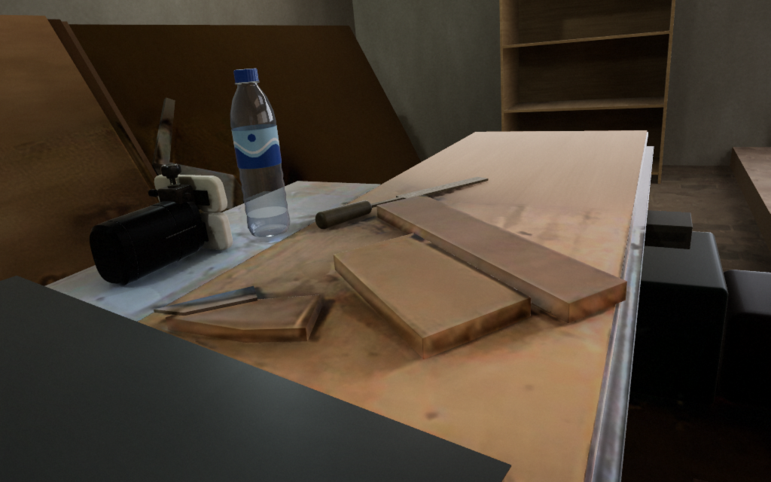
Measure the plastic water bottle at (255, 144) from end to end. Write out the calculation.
True size ≈ 20.3 cm
Endpoints: (247, 82), (269, 236)
Size in pixels = √((269 − 247)² + (236 − 82)²) = 156 px
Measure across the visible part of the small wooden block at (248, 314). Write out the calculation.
True size ≈ 13.9 cm
Endpoints: (171, 314), (318, 314)
Size in pixels = 318 − 171 = 147 px
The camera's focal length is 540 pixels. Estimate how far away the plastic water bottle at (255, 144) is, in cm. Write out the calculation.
Distance from the camera = focal length × true size ÷ size in pixels = 540 × 20.3 ÷ 156 = 70.3 cm
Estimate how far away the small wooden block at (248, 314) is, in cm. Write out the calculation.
Distance from the camera = focal length × true size ÷ size in pixels = 540 × 13.9 ÷ 147 = 51.1 cm
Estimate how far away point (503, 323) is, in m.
0.463
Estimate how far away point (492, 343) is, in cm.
44.3
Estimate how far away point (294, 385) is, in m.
0.362
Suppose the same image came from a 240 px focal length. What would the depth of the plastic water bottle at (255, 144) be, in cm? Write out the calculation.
Distance from the camera = focal length × true size ÷ size in pixels = 240 × 20.3 ÷ 156 = 31.2 cm
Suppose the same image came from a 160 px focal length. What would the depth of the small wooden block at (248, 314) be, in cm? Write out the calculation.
Distance from the camera = focal length × true size ÷ size in pixels = 160 × 13.9 ÷ 147 = 15.1 cm
